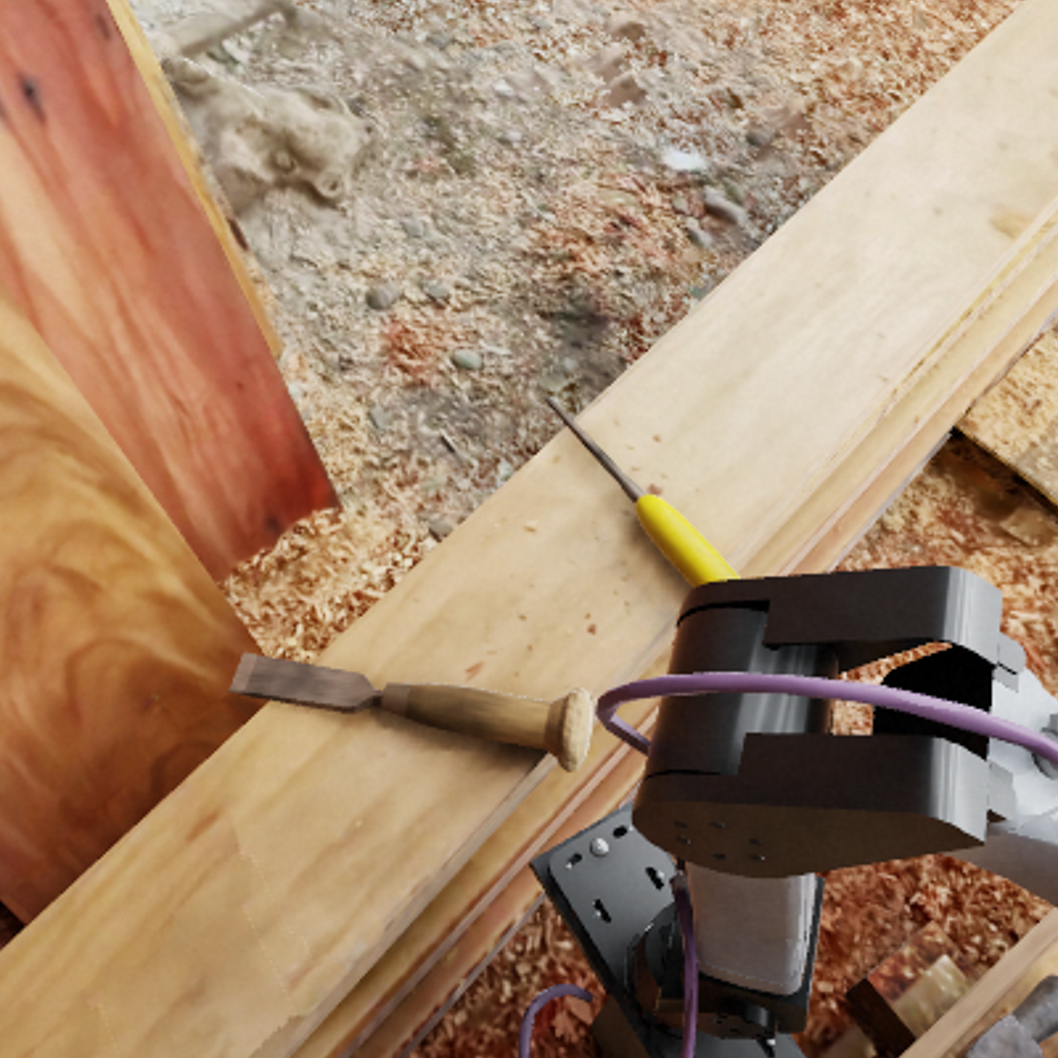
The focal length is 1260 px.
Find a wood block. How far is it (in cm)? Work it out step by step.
Position in the image: (892, 987)
Endpoints: (870, 1026), (959, 950)
Span in the image = √((959 − 870)² + (1026 − 950)²) = 117 px
Physical span ≈ 8.7 cm
Depth = focal length × physical span / span in the image = 1260 × 8.7 / 117 = 93.7 cm
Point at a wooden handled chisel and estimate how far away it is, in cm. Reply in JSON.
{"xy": [456, 702], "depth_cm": 79.6}
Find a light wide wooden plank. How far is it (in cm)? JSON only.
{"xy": [186, 966], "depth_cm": 73.1}
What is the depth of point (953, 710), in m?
0.388
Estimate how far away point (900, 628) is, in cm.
42.1
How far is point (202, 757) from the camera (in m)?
1.004
